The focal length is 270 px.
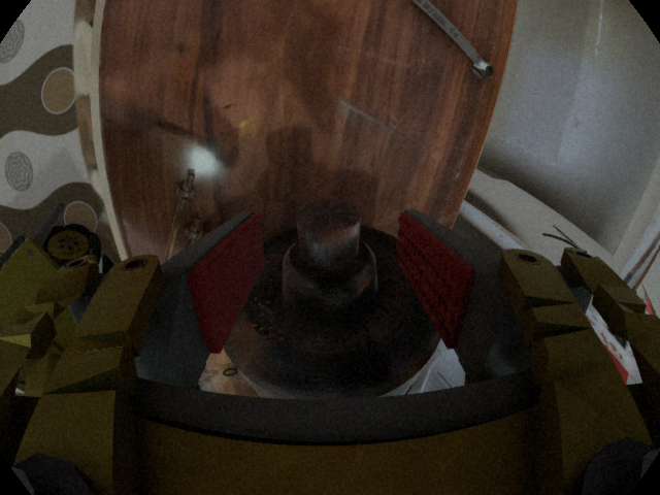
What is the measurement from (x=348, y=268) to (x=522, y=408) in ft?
0.340

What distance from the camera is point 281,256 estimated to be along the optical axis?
15.8cm

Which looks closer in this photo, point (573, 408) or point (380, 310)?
point (573, 408)

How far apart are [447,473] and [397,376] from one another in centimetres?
9.9

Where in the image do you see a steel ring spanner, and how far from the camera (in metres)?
[436,15], 0.121 metres

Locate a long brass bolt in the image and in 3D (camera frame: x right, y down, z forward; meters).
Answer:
[185,196], at (-0.081, -0.028, 0.132)

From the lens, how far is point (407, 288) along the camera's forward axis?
0.137 meters

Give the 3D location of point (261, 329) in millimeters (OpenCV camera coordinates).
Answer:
(-32, 38, 119)

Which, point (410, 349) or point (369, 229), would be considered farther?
point (369, 229)

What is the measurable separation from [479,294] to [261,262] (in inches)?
3.11

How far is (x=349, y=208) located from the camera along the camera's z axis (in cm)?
11.7

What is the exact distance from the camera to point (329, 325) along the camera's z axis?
12.0 centimetres

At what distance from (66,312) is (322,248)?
1.582ft

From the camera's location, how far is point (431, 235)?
0.073 meters

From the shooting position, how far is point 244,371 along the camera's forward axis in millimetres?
107

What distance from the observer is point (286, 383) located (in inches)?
3.97

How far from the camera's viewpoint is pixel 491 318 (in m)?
0.043

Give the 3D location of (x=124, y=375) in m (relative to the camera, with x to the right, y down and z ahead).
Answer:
(-0.020, 0.012, 0.018)

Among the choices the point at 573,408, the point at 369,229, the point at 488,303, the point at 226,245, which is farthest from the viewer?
the point at 369,229
